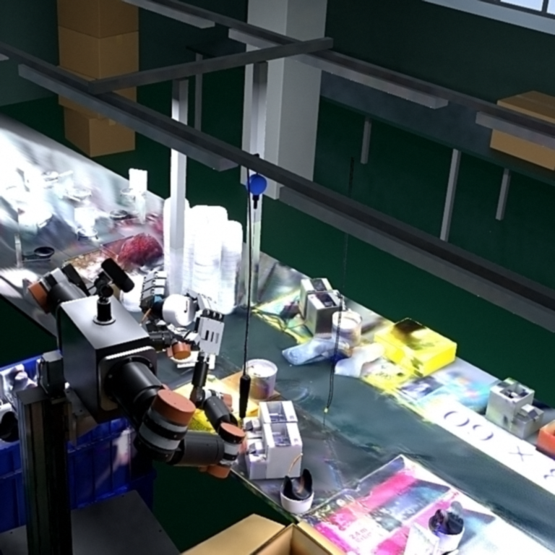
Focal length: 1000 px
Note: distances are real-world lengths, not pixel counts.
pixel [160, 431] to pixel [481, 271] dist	3.3 ft.
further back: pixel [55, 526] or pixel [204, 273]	Pixel [204, 273].
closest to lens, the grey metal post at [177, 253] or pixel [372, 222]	Pixel [372, 222].
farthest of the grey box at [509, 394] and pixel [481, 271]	The grey box at [509, 394].
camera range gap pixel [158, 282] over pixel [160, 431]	2.0 ft.
